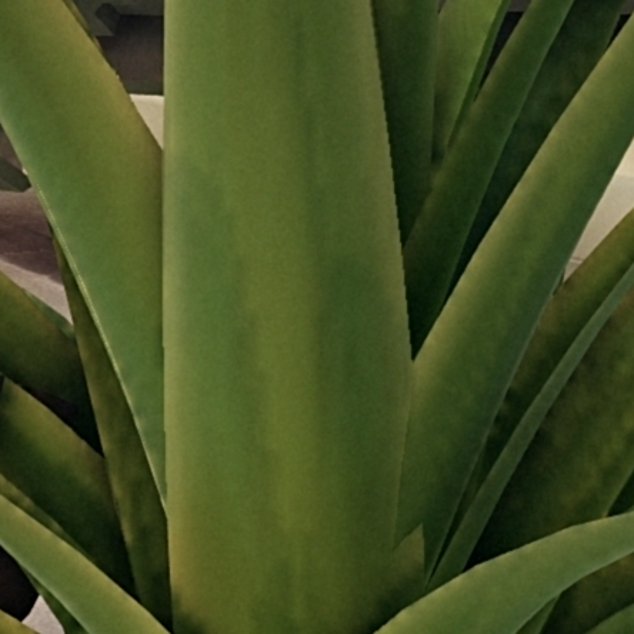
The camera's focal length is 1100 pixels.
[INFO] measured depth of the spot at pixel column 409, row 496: 6 cm
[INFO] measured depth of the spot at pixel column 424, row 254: 6 cm
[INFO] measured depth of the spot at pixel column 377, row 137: 4 cm
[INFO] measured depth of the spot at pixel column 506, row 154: 8 cm
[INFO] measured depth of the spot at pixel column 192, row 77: 4 cm
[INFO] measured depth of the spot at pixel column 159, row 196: 5 cm
